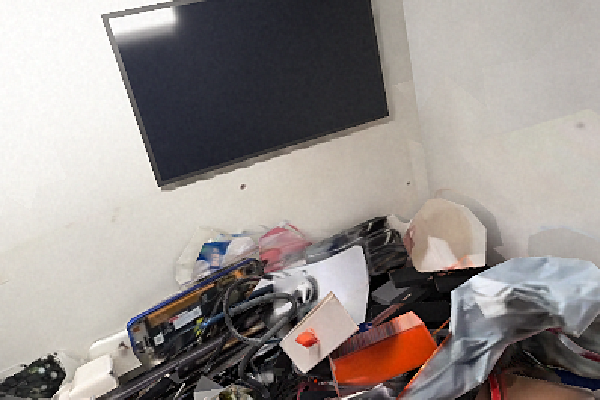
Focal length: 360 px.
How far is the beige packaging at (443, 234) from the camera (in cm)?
38.6
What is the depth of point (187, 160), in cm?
40.0
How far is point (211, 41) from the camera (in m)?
0.39
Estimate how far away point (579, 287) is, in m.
0.26
